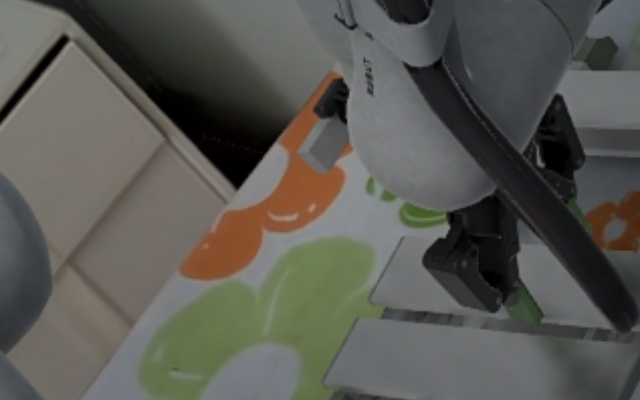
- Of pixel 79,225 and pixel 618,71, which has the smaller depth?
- Looking at pixel 79,225 and pixel 618,71, what sits nearer the lens is pixel 618,71.
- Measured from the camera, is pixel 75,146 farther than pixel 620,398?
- Yes
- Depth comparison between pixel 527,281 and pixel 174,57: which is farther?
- Of pixel 527,281 and pixel 174,57, the more distant from the viewpoint is pixel 174,57.
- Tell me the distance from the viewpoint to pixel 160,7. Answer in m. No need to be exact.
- The distance between the camera and pixel 160,7 comes out to 2.9 metres.
